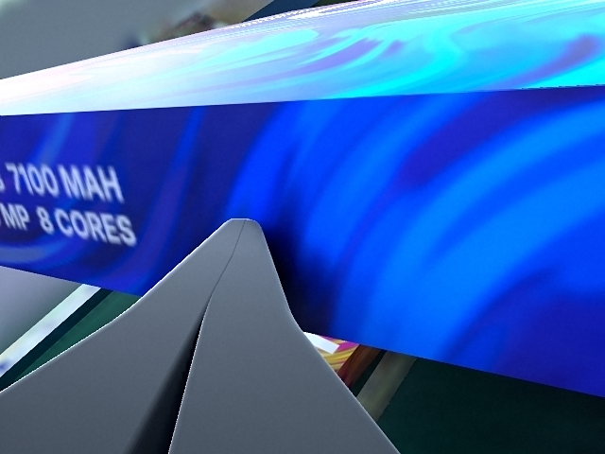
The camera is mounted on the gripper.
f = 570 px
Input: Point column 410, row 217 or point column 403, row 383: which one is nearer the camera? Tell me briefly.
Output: Point column 410, row 217 is closest.
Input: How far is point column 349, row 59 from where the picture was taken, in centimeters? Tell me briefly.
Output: The depth is 9.9 centimeters.
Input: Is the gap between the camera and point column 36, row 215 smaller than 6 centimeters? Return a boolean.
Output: false
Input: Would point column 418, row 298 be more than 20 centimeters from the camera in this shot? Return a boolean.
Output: false
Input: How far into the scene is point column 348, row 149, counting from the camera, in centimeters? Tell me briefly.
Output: About 7.0 centimeters.
